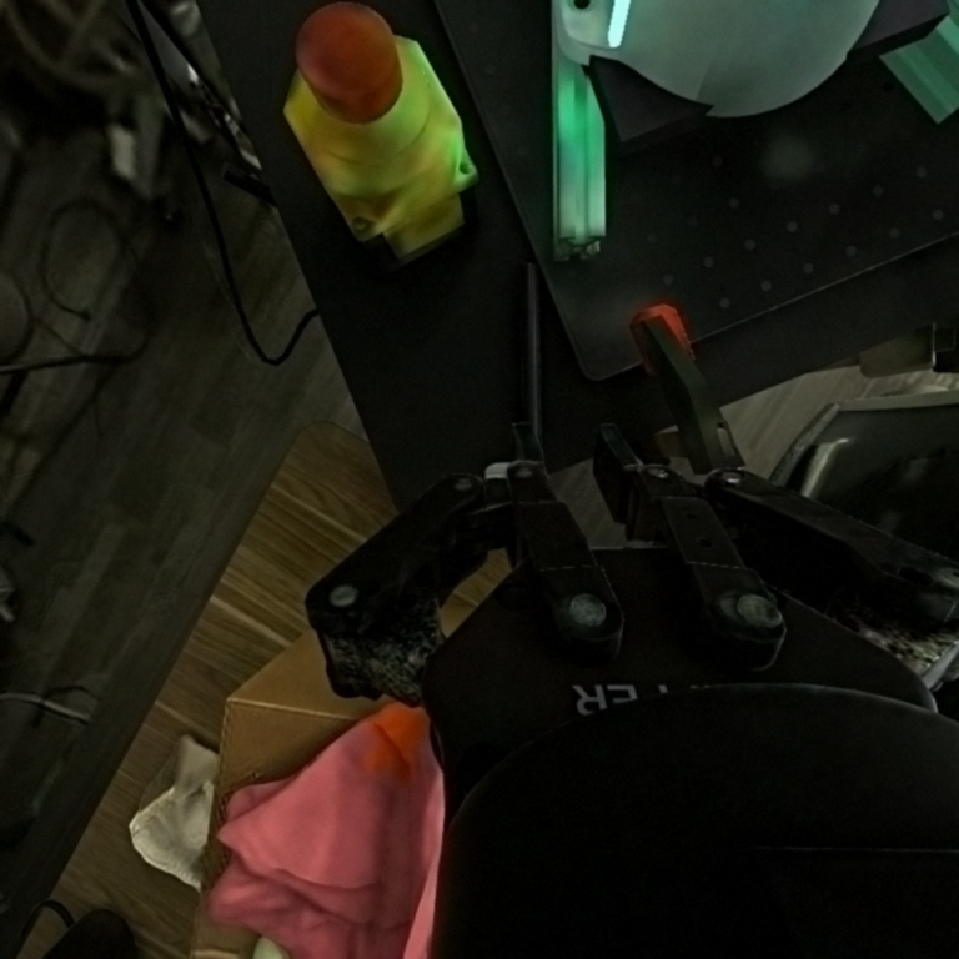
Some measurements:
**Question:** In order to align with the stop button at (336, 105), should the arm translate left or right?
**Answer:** left

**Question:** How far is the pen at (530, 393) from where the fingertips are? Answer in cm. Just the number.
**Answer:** 10.4

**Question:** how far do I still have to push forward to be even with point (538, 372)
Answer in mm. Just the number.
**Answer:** 112

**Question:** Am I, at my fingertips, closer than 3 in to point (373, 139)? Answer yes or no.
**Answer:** no

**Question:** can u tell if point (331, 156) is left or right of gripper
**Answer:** left

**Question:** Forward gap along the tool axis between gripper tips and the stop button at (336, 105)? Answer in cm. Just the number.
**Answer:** 8.1

